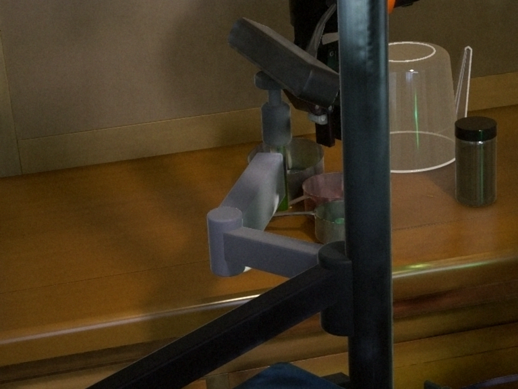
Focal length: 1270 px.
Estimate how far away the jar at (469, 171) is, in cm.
130.1
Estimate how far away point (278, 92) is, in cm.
109.3
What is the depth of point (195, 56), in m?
1.51
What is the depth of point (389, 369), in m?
0.90
